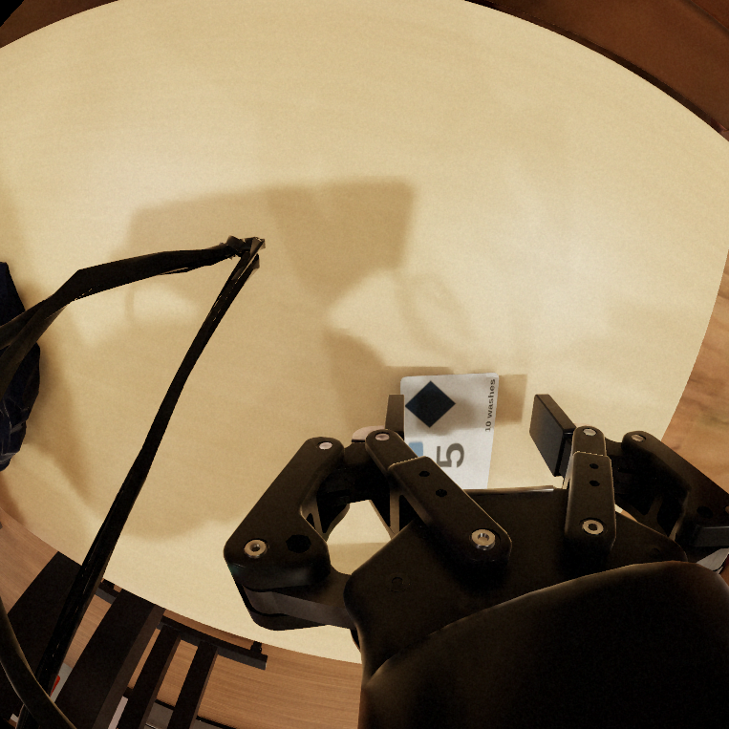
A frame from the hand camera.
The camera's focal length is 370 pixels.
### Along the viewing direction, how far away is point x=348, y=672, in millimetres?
1000 mm

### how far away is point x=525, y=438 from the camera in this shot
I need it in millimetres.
184 mm

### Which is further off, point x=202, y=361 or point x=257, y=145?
Point x=202, y=361

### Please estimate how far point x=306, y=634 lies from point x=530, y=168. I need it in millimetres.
369 mm

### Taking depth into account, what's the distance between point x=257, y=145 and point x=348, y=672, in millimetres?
1469 mm

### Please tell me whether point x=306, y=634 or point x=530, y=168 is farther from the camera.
Point x=306, y=634

